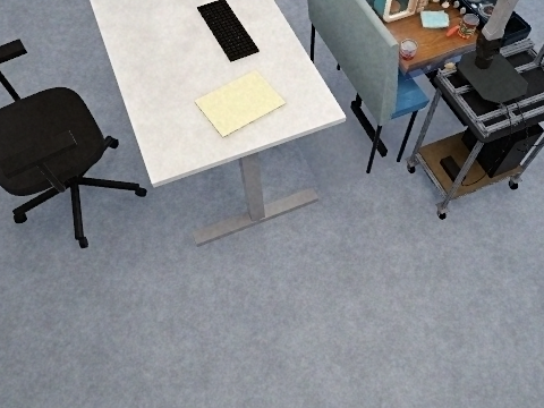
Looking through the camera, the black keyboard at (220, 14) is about 2.02 m away.
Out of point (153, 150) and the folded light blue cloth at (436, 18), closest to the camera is point (153, 150).
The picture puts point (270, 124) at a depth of 1.75 m.
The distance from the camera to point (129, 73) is 1.90 m.
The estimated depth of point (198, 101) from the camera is 1.80 m.
